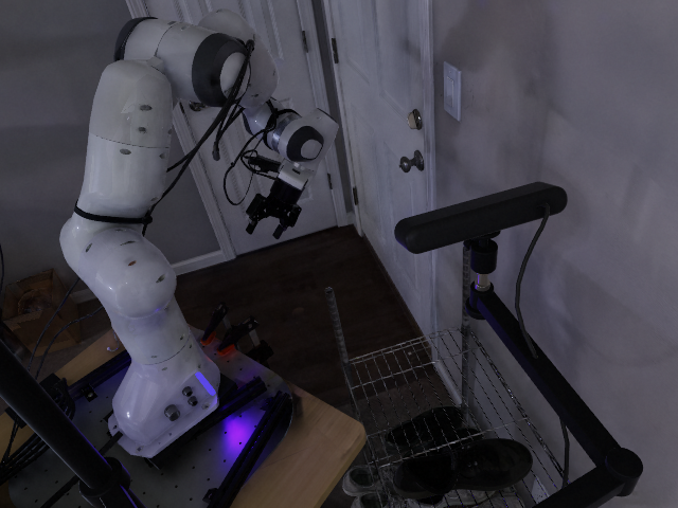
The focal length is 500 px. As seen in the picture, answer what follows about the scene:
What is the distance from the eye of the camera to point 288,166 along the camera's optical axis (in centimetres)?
117.6

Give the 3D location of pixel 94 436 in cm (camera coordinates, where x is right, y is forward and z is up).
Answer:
(-47.9, 97.8, -35.8)

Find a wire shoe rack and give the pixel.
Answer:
[348,377]

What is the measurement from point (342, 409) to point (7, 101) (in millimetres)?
1865

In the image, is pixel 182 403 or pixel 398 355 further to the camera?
pixel 398 355

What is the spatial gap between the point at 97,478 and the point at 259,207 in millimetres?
807

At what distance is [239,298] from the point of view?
2.590 metres

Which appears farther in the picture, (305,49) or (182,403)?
(305,49)

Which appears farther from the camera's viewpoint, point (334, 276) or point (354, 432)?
point (334, 276)

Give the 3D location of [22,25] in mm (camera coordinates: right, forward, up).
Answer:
(-1217, 1918, 878)

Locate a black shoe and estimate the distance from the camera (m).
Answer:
[496, 461], 1.106 m

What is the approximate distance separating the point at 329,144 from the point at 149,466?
776mm

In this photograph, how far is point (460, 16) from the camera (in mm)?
1061

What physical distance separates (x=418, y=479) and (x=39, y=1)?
82.94 inches

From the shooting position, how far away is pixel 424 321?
2.099 m

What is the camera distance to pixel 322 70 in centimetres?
234.5

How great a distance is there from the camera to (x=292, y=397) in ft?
3.252

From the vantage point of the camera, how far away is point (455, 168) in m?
1.321

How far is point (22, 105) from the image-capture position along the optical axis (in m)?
2.081
